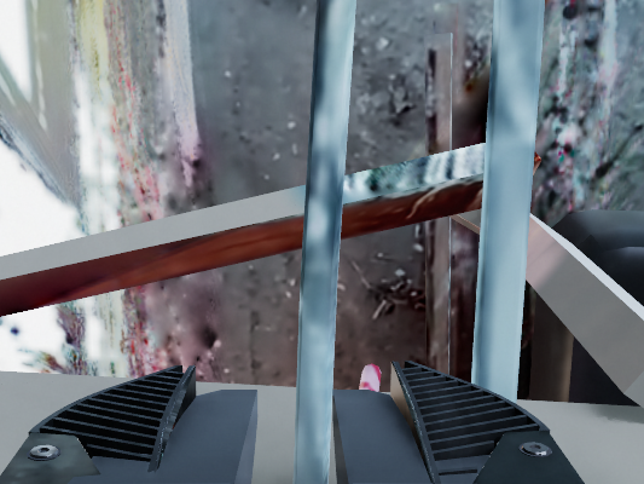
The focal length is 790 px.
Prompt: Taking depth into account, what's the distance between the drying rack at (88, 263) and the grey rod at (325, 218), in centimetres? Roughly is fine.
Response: 18 centimetres

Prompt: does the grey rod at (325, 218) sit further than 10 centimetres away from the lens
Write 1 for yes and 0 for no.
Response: 1

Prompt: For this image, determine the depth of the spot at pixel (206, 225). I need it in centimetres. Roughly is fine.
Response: 38 centimetres

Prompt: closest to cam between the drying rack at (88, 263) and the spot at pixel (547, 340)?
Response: the drying rack at (88, 263)

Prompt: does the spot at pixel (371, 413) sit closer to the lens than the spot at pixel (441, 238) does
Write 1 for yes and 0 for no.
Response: 1

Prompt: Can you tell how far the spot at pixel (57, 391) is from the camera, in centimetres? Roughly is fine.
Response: 29 centimetres

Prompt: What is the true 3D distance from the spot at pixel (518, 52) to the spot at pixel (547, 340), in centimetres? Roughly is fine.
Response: 54 centimetres

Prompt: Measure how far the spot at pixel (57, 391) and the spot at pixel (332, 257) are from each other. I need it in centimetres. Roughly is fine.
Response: 14 centimetres

